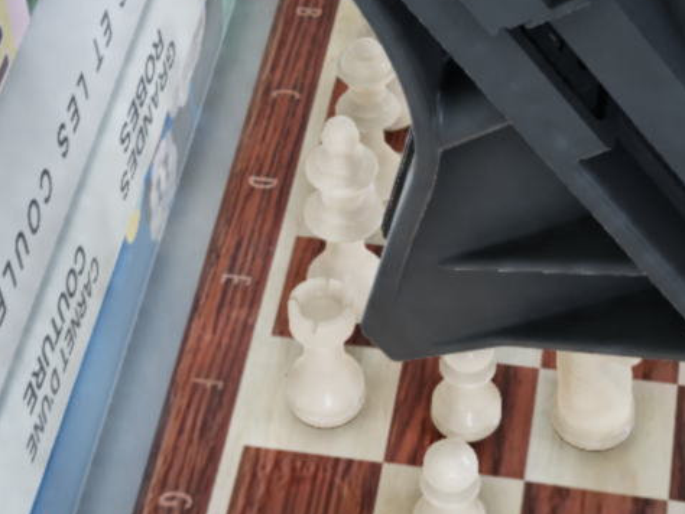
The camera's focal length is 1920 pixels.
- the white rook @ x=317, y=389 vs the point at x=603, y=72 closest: The point at x=603, y=72
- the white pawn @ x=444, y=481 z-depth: 374 millimetres
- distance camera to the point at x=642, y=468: 406 millimetres
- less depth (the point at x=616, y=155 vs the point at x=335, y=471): The point at x=616, y=155
